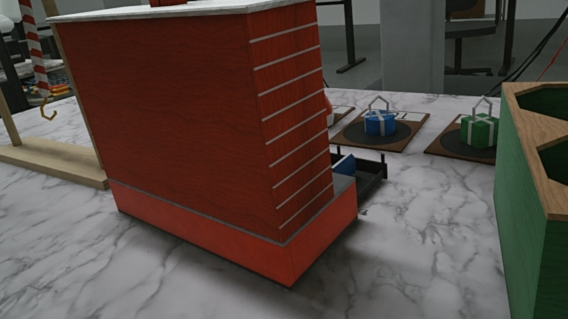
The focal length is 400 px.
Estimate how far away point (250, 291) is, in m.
0.337
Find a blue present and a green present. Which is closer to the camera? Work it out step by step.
Blue present: pixel (376, 120), depth ~ 59.4 cm
Green present: pixel (472, 126), depth ~ 52.7 cm
Comparison: 52.7 < 59.4
Answer: green present
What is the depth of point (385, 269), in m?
0.345
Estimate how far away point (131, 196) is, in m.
0.445
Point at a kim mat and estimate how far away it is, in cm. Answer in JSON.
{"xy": [484, 156], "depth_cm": 50.8}
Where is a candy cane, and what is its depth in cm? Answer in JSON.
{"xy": [40, 75], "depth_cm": 59.2}
